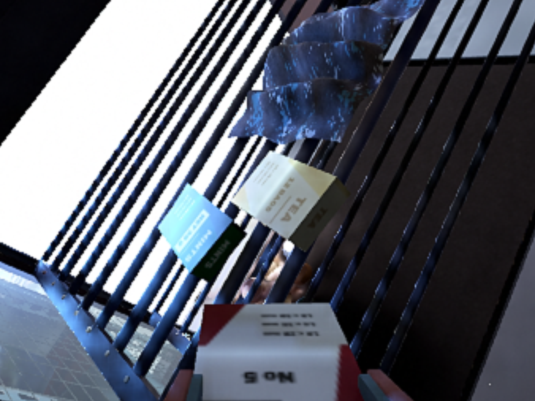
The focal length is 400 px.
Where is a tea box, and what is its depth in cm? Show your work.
Position in the image: (292, 205)
Endpoints: (268, 228), (313, 166)
Apparent size = sqrt((313 - 268)^2 + (228 - 166)^2) = 77 px
Physical size: about 5.7 cm
Distance = focal length * physical size / apparent size = 400 * 5.7 / 77 = 29.6 cm
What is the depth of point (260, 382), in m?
0.12
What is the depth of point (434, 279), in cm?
72.4
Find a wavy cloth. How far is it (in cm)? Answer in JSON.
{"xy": [337, 62], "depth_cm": 35.5}
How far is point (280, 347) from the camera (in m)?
0.14
